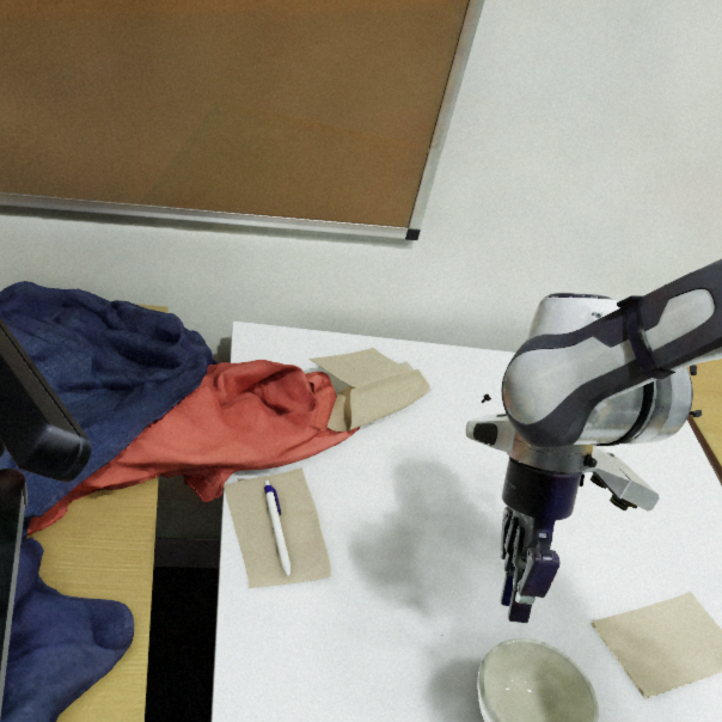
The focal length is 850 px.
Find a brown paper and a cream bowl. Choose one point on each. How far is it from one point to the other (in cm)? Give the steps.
Brown paper: pixel (652, 640), depth ≈ 106.1 cm
Cream bowl: pixel (521, 672), depth ≈ 97.9 cm
Difference across the image ≈ 18.4 cm
Depth difference = 106.1 - 97.9 = 8.2 cm
Distance = √(difference across the image² + depth difference²) = √(18.4² + 8.2²) = 20.1 cm
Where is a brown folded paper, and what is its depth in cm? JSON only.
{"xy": [386, 393], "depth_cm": 129.2}
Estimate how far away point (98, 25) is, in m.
1.100
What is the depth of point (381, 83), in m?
1.178
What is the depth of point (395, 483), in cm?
119.7
